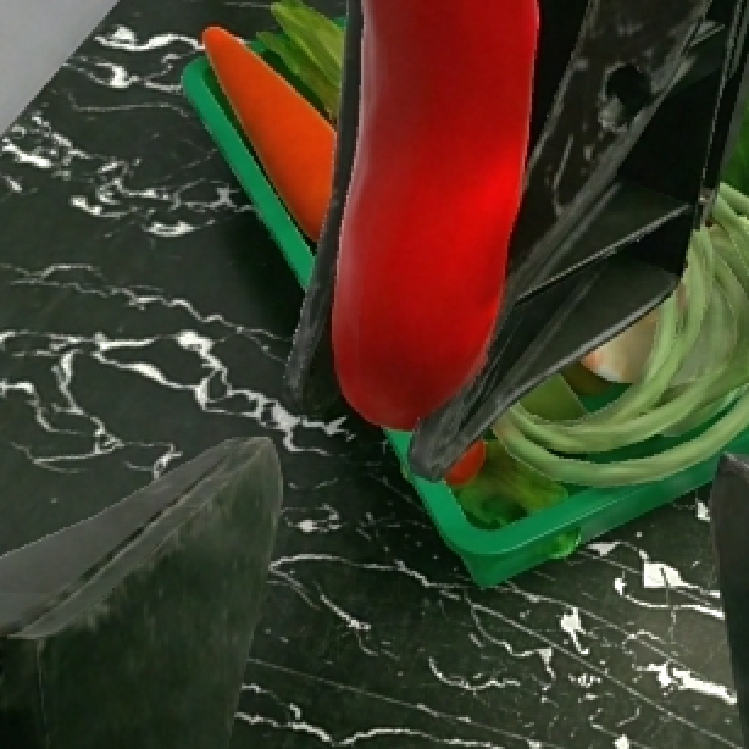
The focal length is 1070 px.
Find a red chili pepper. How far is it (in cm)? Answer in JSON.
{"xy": [435, 81], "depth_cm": 14.7}
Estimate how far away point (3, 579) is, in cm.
9.1
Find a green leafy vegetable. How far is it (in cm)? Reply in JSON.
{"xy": [313, 35], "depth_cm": 61.4}
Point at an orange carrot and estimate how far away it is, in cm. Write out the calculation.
Pixel: (298, 164)
Edge pixels: (251, 142), (314, 108)
Size in pixels = sqrt((314 - 251)^2 + (142 - 108)^2) = 72 px
Actual size ≈ 3.8 cm
Distance from the camera = focal length * actual size / size in pixels = 1070 * 3.8 / 72 = 56.5 cm
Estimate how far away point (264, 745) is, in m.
0.438
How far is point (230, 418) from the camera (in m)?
0.538
